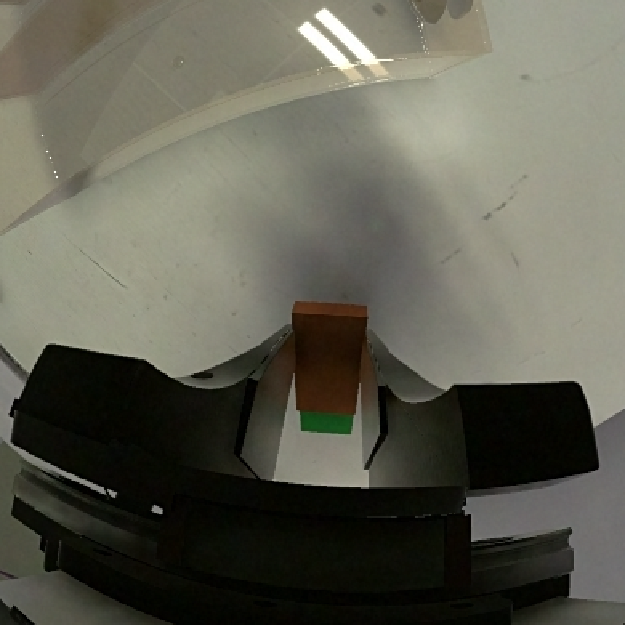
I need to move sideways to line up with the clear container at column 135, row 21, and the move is 0.105m to the left.
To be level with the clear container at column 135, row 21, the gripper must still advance 0.087m.
